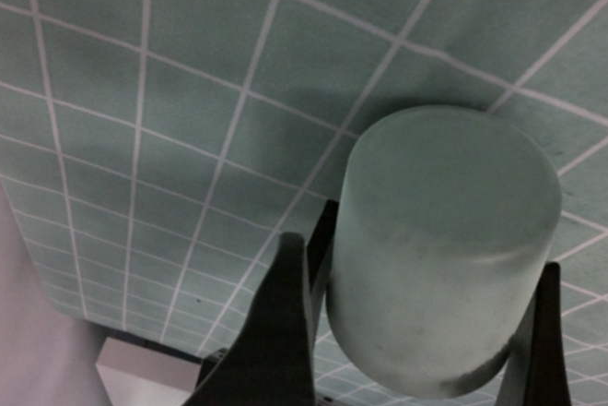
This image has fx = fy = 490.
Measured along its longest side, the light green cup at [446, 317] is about 102mm.
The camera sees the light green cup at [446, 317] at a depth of 139mm.
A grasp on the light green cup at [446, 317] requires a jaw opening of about 59mm.
